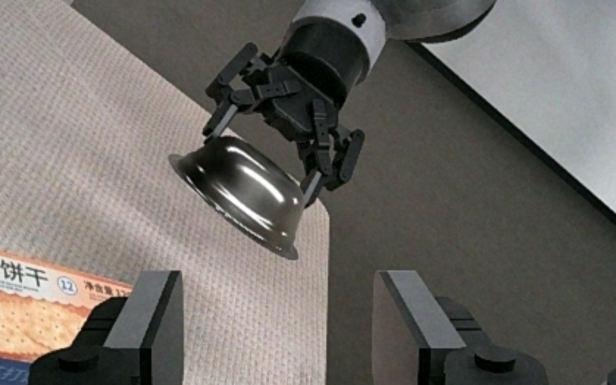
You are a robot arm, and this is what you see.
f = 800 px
**Question:** Tell me the distance from the viewpoint to the steel bowl seen at (256, 185). [mm]
**Answer:** 596 mm

**Question:** Please report the distance between the lens and point (91, 372). [mm]
**Answer:** 97 mm

**Question:** does point (19, 268) sit further than 330 mm away from the lens
Return a boolean.
**Answer:** true

**Question:** Estimate the depth separation of point (156, 78) relative to point (322, 137). [mm]
**Answer:** 369 mm

**Question:** Of point (177, 140) and point (94, 146), which sits deeper in the scene?
**Answer:** point (177, 140)

**Question:** At what distance from the camera does point (178, 147) appear? [mm]
**Answer:** 970 mm

**Question:** Please compute the straight-line distance between the steel bowl seen at (256, 185) and point (178, 147). [mm]
**Answer:** 396 mm

**Question:** Using depth, how far is point (177, 140) from point (91, 372)? [mm]
**Answer:** 898 mm

